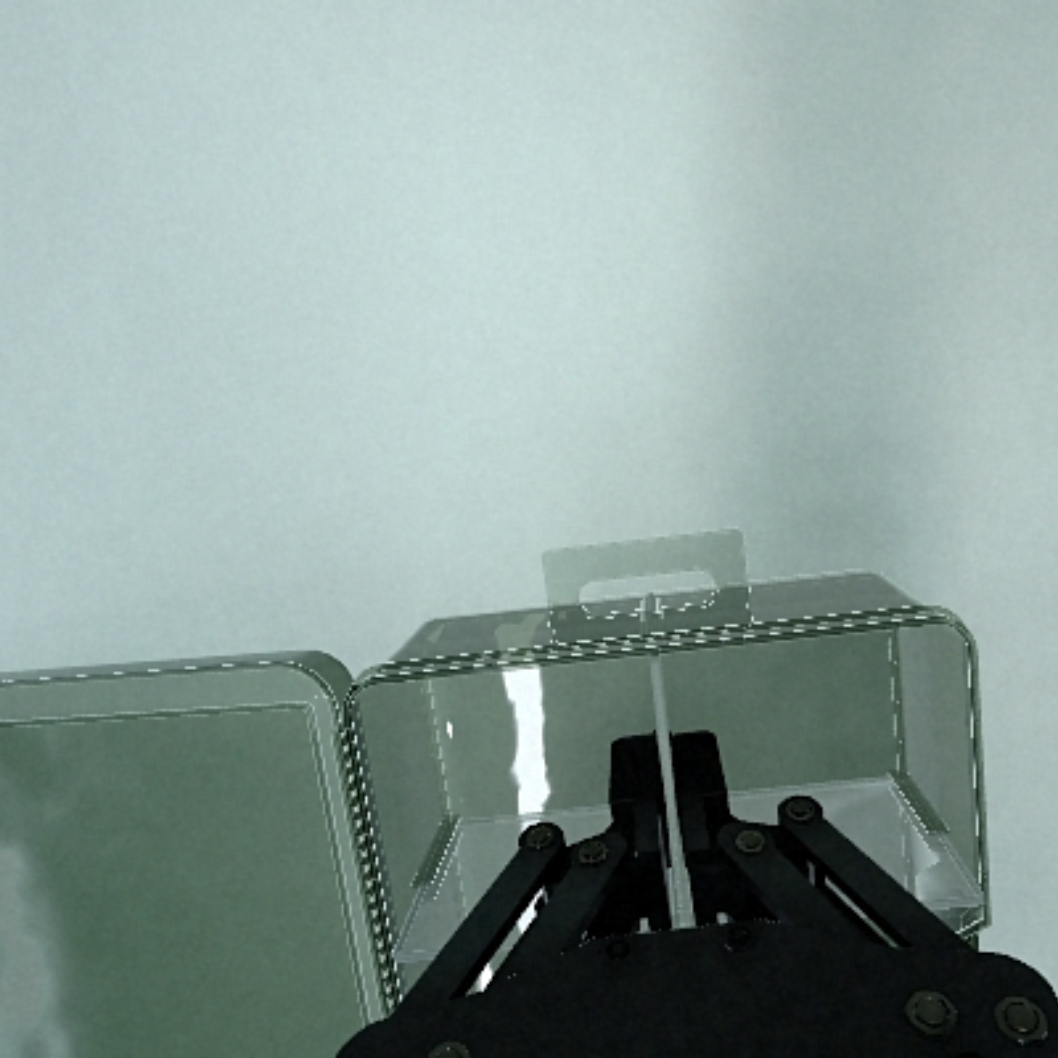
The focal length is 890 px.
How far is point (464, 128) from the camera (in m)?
0.186
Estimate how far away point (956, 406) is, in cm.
19.5
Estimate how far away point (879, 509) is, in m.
0.199
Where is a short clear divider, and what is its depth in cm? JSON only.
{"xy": [662, 726], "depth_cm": 15.5}
